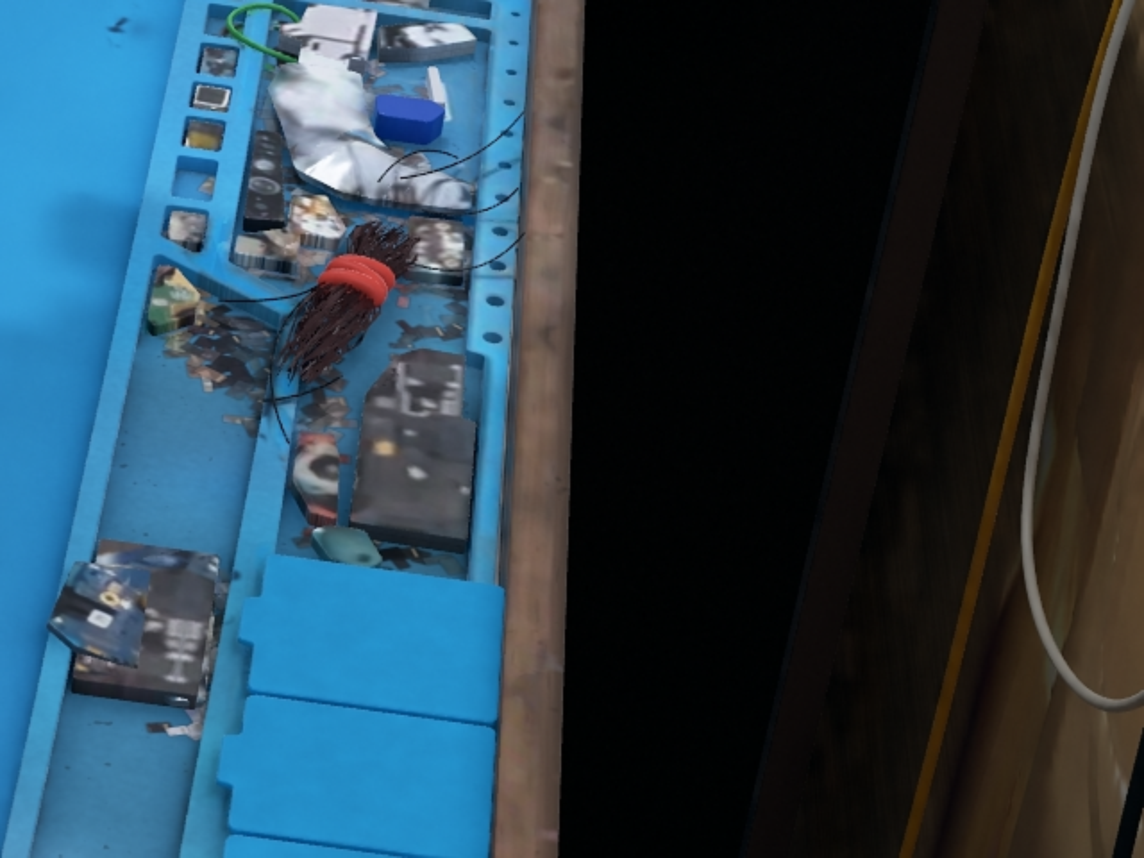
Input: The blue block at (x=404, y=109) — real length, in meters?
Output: I'd guess 0.018 meters.
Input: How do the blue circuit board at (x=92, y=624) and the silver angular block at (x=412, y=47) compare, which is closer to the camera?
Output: It's the blue circuit board.
